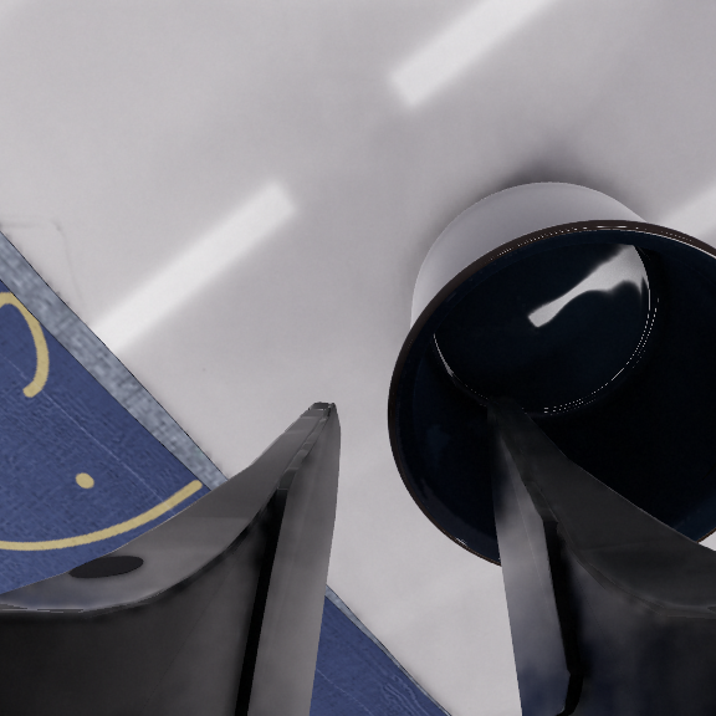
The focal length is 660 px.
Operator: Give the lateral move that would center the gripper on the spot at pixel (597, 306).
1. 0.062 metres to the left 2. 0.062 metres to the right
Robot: 2. 0.062 metres to the right
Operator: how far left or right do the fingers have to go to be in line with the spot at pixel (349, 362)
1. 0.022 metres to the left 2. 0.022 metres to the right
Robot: 1. 0.022 metres to the left
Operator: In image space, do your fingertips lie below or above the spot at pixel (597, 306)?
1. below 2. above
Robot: 1. below
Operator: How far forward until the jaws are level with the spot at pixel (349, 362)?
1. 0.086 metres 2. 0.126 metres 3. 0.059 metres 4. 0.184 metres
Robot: 3. 0.059 metres
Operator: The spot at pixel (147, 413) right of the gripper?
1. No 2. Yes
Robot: 1. No
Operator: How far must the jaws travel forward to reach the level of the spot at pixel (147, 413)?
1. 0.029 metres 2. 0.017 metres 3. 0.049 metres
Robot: 3. 0.049 metres
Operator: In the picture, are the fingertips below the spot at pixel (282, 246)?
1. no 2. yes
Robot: 2. yes
